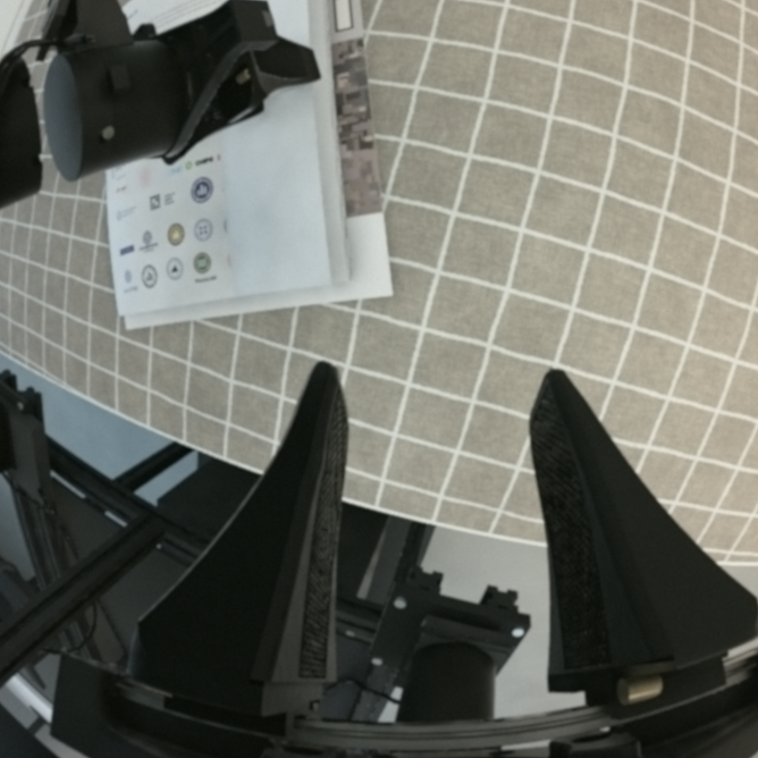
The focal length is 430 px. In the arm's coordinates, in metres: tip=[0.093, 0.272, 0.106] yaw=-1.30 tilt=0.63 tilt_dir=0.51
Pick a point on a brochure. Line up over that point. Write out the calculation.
Brochure: pixel (355, 143)
Going straight down, the gripper lands at: (468, 308)
Error right in the picture ~ -0.074 m
Error up in the picture ~ 0.109 m
Picture right, in the arm's axes = (cos(yaw), sin(yaw)) = (cos(-1.30), sin(-1.30)) = (0.267, -0.964)
Picture up, in the arm's axes = (-sin(yaw), cos(yaw)) = (0.964, 0.267)
Move = error right * picture right + error up * picture up = -0.074 * (0.267, -0.964) + 0.109 * (0.964, 0.267) = (0.085, 0.100) m
New position = tip + move = (0.093, 0.272) + (0.085, 0.100) = (0.178, 0.372) m
Length of the move = sqrt(0.085**2 + 0.100**2) = 0.131 m
Lined up to begin with (within 0.02 m)? 0.131 >= 0.02, so no
